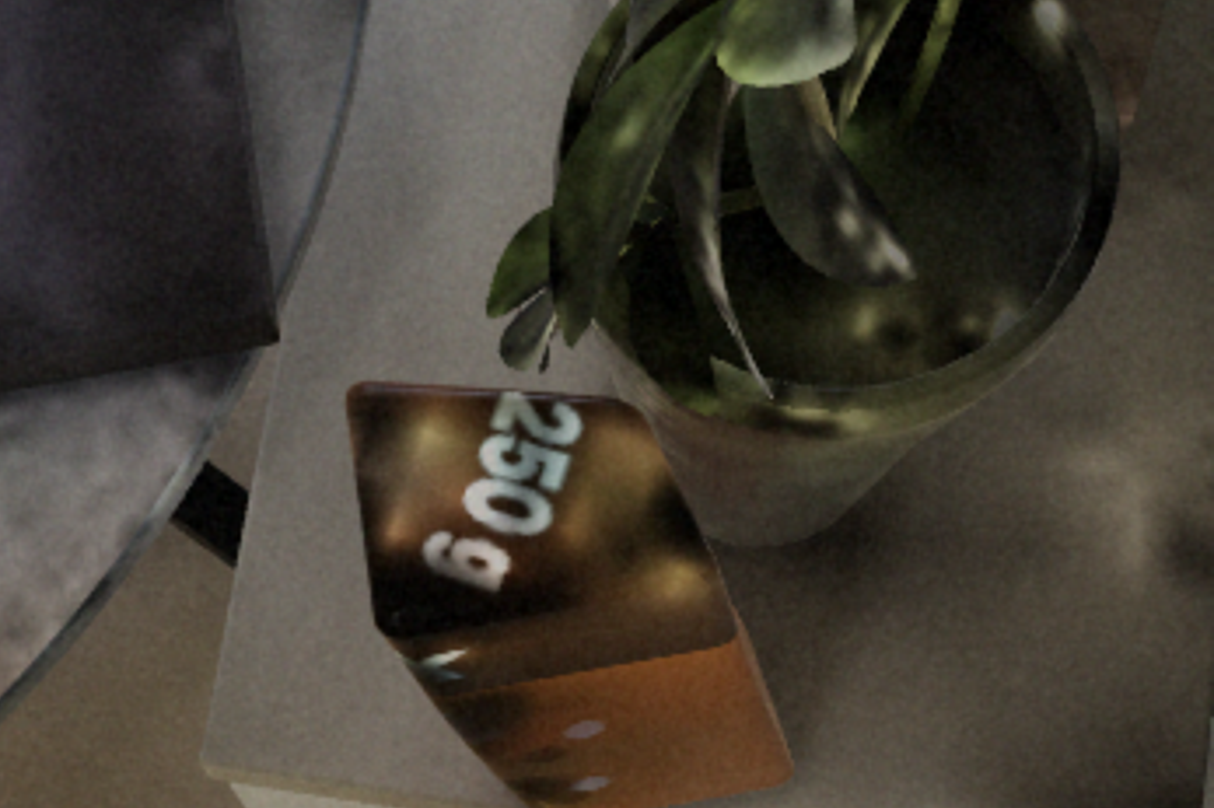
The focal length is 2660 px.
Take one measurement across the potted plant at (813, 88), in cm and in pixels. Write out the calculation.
Real span ≈ 17.6 cm
Endpoints: (614, 7), (1111, 209)
Apparent span = √((1111 - 614)² + (209 - 7)²) = 536 px
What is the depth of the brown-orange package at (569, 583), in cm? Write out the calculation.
Real span ≈ 10.5 cm
Endpoints: (392, 646), (703, 536)
Apparent span = √((703 - 392)² + (646 - 536)²) = 330 px
Distance = focal length × real span / apparent span = 2660 × 10.5 / 330 = 84.6 cm
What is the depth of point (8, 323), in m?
1.005
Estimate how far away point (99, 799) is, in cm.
174.0
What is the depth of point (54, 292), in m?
1.006
